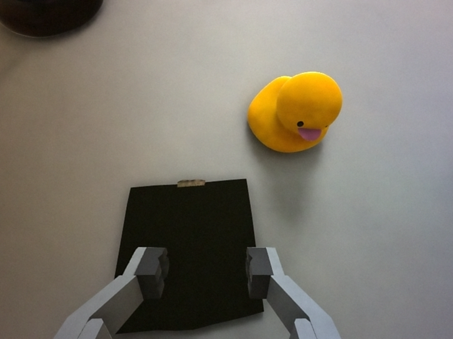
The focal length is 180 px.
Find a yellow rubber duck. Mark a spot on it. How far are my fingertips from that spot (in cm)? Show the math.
Where the fingertips would meet: pixel (207, 253), depth ≈ 10.1 cm
Yellow rubber duck: pixel (283, 109), depth ≈ 12.2 cm
Forward = object depth − fingertip depth = 12.2 − 10.1 = 2.1 cm
Right of the fingertips ≈ 5.0 cm
Down from the fingertips ≈ -8.8 cm
Straight-line distance = √(forward² + right² + down²) = √(2.1² + 5.0² + (-8.8)²) = 10.3 cm
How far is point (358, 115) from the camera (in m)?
0.177
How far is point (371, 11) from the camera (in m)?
0.219
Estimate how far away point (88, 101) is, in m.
0.174
